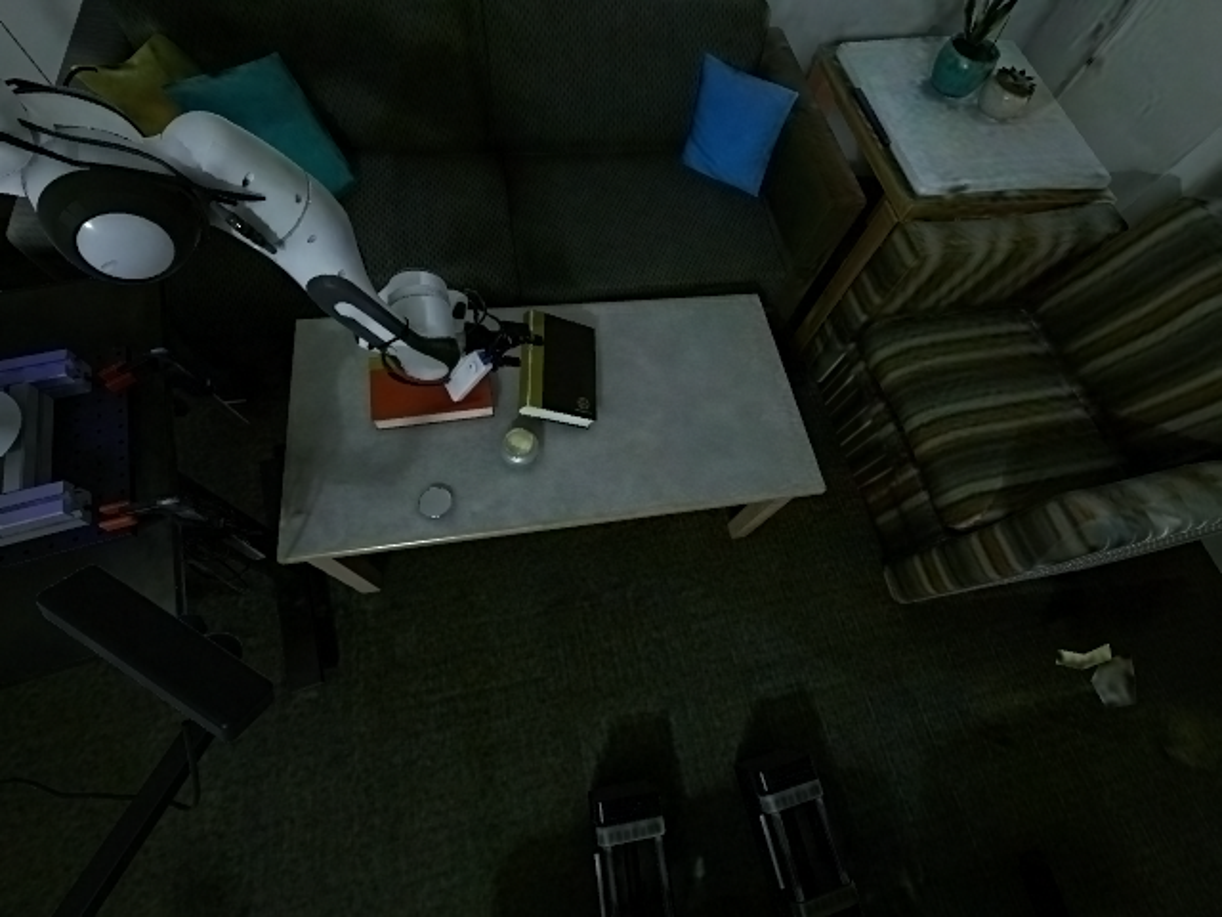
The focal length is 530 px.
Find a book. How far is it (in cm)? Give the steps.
Pixel: (569, 388)
Edges: (519, 367), (595, 371)
Size in the image = √((595 − 519)² + (371 − 367)²) = 76 px
Physical size ≈ 17.0 cm
Distance = focal length × physical size ÷ size in the image = 530 × 17.0 ÷ 76 = 118.6 cm
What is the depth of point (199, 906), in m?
1.092
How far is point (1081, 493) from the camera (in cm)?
101.0
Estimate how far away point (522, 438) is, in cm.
107.2
